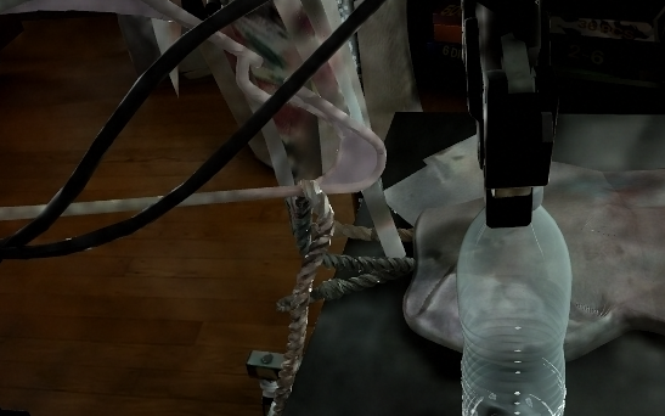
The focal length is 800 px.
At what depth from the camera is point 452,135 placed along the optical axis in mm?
817

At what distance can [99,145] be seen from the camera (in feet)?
0.782

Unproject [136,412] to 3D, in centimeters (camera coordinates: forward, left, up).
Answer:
(117.0, 29.0, -30.3)

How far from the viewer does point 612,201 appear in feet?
2.102

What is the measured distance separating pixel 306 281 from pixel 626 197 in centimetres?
29.0

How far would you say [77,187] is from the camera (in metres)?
0.245

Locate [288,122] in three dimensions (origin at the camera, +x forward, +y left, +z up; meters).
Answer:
(0.628, 0.034, 0.067)

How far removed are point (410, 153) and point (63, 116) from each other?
136.8cm

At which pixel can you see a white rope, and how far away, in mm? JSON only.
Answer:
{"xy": [314, 251], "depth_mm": 508}

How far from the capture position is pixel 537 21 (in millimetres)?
322

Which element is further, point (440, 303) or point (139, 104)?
point (440, 303)

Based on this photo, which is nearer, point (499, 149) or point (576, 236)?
point (499, 149)

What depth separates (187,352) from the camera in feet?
4.119

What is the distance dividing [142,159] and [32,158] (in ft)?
0.917

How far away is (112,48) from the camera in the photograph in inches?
87.50

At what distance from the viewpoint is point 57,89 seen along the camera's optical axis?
2066 mm

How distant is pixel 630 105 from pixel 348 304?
1132mm

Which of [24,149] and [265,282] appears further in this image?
[24,149]
